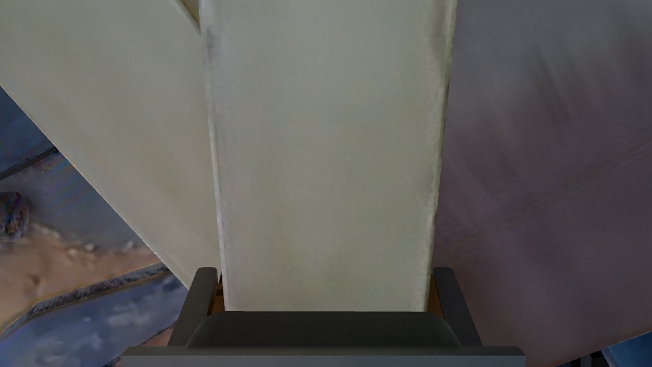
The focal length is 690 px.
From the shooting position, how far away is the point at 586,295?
207 mm

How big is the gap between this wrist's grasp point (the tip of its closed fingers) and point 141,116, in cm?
6.1

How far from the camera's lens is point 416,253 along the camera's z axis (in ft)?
0.386

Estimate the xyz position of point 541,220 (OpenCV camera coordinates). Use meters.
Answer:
(0.061, 0.011, 0.195)

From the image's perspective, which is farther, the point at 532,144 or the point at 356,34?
the point at 532,144

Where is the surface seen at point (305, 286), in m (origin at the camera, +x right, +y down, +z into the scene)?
(-0.004, 0.018, 0.121)

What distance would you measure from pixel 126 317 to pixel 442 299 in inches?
12.12

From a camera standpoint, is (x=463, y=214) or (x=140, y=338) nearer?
(x=463, y=214)

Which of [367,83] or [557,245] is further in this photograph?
[557,245]

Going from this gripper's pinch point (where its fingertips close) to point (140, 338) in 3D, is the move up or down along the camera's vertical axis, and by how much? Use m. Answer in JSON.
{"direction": "down", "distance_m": 0.068}

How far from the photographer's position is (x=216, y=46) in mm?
100

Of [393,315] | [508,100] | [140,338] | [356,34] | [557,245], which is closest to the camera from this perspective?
[393,315]

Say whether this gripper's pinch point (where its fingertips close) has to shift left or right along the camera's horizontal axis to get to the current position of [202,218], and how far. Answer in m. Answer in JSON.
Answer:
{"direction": "left", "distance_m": 0.031}

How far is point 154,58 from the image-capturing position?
15.4 centimetres

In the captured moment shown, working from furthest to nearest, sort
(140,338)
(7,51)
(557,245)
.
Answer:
(140,338) → (557,245) → (7,51)

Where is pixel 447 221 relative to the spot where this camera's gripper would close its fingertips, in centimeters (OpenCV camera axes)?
(3.5, -1.3, 5.3)

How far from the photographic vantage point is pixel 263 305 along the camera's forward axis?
123 millimetres

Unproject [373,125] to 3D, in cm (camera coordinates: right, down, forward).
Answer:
(0.7, -0.9, 10.6)

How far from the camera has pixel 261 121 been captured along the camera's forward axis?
0.348 ft

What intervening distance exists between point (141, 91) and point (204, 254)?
46 mm

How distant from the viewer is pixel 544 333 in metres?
0.214

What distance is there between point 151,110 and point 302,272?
63mm

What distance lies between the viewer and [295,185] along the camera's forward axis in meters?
0.111

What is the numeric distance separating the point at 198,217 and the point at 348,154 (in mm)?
75

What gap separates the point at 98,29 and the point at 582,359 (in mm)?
836

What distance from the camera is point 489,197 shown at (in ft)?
0.629
